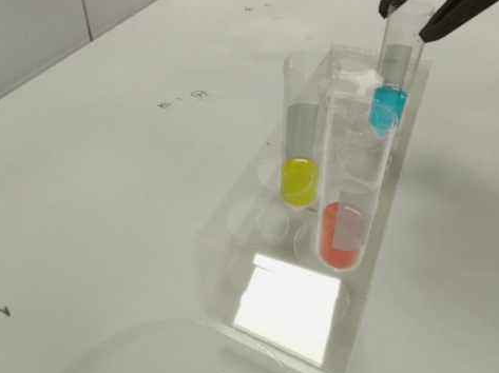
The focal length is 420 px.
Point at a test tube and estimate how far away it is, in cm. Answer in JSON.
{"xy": [396, 52], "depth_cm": 30.2}
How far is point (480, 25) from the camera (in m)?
0.575
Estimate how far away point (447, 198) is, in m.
0.312
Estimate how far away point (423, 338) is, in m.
0.228
